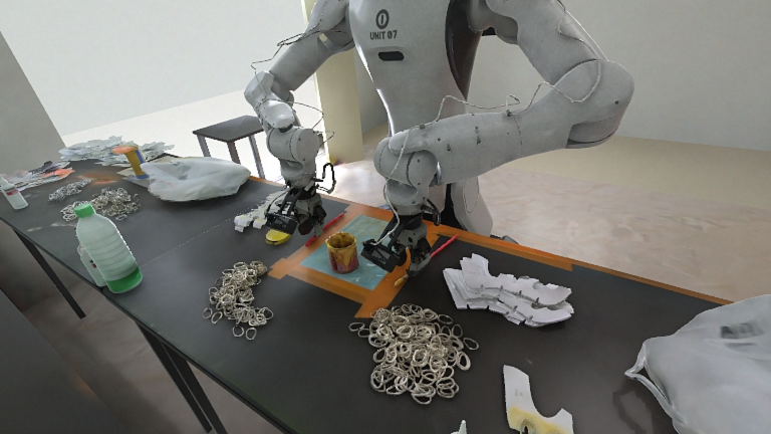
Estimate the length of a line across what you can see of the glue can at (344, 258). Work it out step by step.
Actual span ≈ 9.9 cm
Edge pixels: (338, 232), (348, 274)
Span in pixels = √((348 - 338)² + (274 - 232)²) = 43 px
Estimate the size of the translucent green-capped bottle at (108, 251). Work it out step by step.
Actual span ≈ 18.5 cm
Edge pixels: (87, 217), (132, 289)
Span in pixels = √((132 - 87)² + (289 - 217)²) = 85 px
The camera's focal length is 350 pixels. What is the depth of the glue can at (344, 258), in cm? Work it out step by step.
Distance = focal length × actual span / span in pixels = 350 × 9.9 / 43 = 80.6 cm
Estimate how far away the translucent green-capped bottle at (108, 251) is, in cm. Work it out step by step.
Distance = focal length × actual span / span in pixels = 350 × 18.5 / 85 = 76.2 cm
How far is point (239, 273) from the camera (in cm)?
78.0
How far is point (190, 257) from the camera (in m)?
0.885
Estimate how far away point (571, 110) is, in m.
0.518
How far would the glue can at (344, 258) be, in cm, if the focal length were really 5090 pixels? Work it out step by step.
Distance = focal length × actual span / span in pixels = 5090 × 9.9 / 43 = 1171.9 cm
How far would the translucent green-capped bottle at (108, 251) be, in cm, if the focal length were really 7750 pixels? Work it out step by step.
Distance = focal length × actual span / span in pixels = 7750 × 18.5 / 85 = 1686.8 cm
